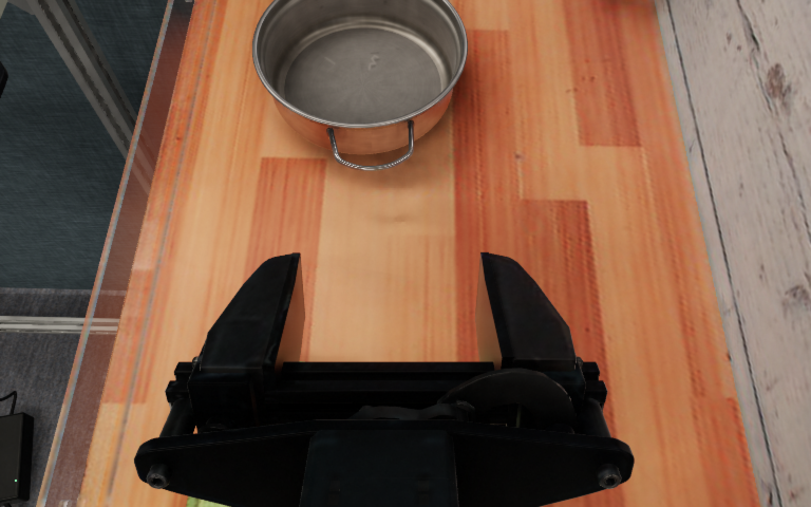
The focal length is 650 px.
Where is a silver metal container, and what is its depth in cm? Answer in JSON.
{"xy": [416, 60], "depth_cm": 33.6}
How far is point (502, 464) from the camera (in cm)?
13.4
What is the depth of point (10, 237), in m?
0.856
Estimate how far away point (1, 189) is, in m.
0.753
